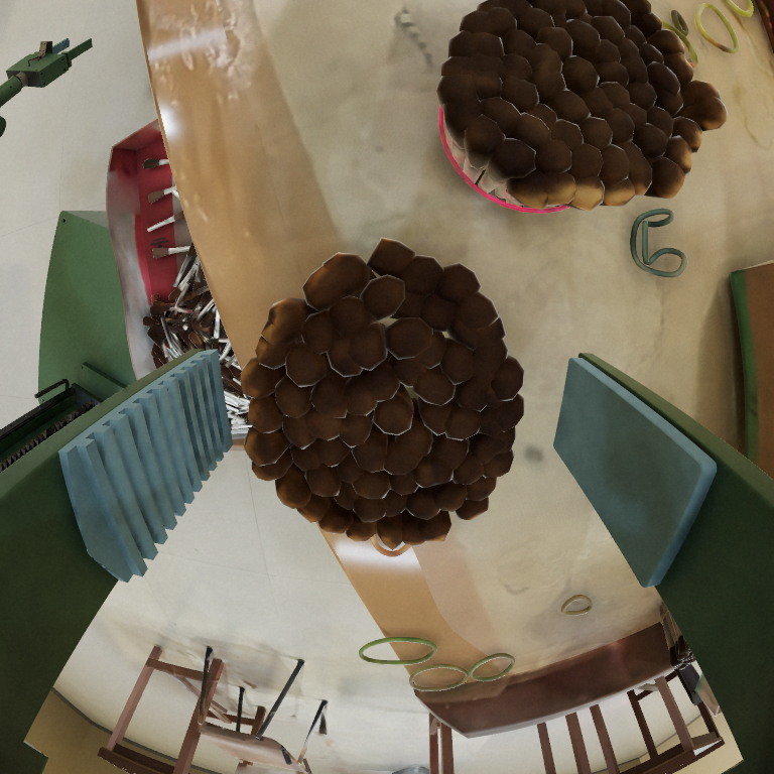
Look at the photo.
- Test item: indicate whether the green rubber band at <638, 220> is located left or right of the gripper.
- Right.
- Is the gripper lined up with point <258, 81> to within 4 cm? Write 1 for yes and 0 for no.
- 0
- Is point <586, 642> at a distance of less than 50 cm from the tips of the gripper fingers? Write 1 for yes and 0 for no.
- 1
- For the fingers to point straight at point <588, 525>, how much horizontal and vertical travel is needed?
- Right by 9.5 cm; down by 8.7 cm.
